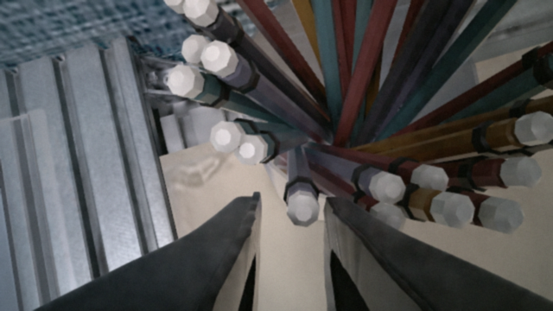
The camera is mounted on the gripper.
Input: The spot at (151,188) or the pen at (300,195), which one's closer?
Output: the pen at (300,195)
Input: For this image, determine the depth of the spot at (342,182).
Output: 12.7 cm
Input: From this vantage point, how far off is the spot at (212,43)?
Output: 9.4 cm
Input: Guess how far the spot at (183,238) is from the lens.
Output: 6.6 cm
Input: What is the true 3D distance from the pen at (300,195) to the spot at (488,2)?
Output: 8.5 cm
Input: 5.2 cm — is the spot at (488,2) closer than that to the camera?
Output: nope
